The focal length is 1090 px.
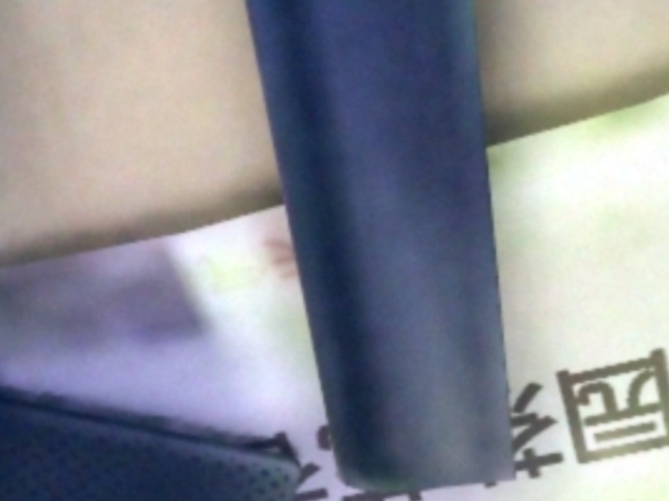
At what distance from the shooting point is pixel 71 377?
0.442 ft

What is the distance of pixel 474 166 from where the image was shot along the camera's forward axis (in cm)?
11.2

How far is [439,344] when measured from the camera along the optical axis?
12.1 cm

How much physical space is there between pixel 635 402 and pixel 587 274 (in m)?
0.019

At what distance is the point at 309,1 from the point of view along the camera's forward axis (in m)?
0.106

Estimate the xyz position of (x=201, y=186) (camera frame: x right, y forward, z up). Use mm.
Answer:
(-15, 125, 7)

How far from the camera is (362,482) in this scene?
0.431 feet

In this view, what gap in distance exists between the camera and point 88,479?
5.44 inches

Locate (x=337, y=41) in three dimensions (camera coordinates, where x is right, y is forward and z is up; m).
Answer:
(0.000, 0.108, 0.020)

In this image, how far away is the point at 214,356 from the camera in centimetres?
13.2

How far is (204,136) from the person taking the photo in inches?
4.81
